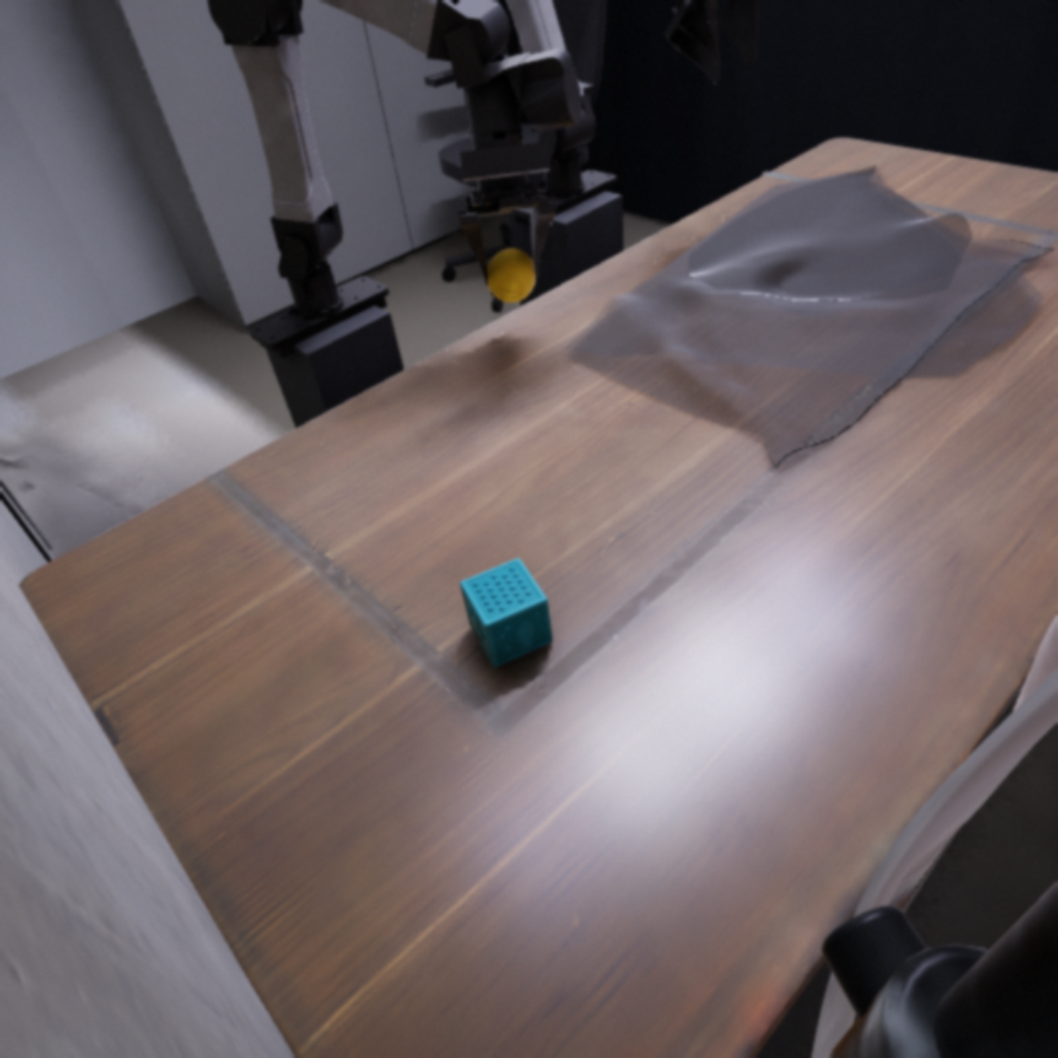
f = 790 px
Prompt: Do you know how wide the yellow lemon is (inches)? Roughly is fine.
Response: 2 in

